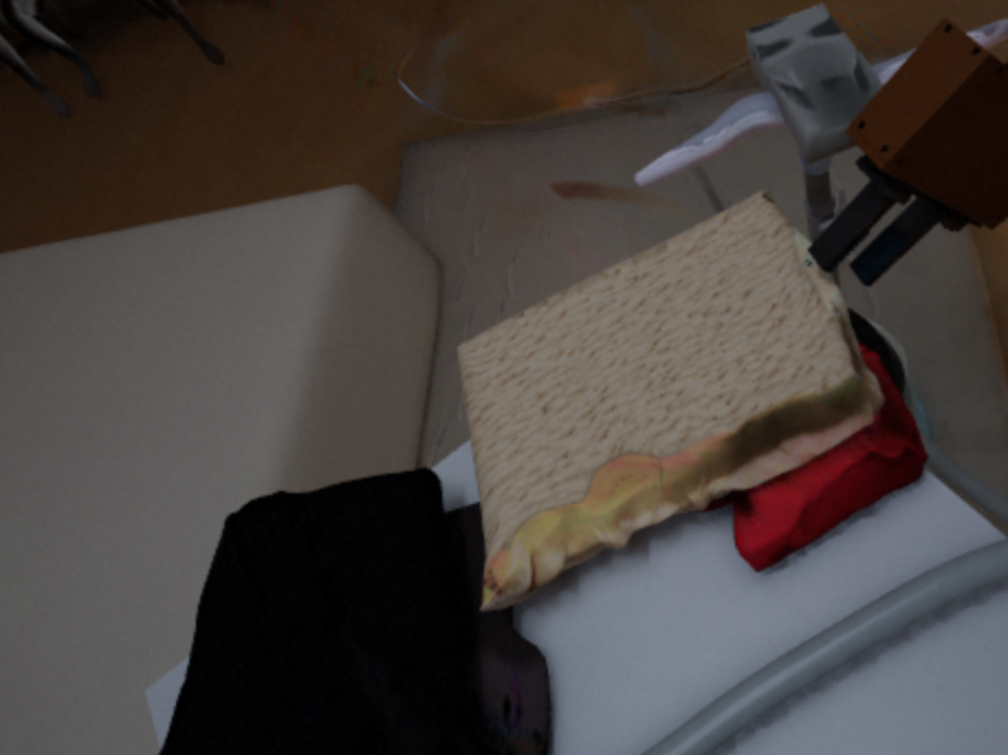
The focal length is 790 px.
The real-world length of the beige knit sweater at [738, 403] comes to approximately 308 millimeters.
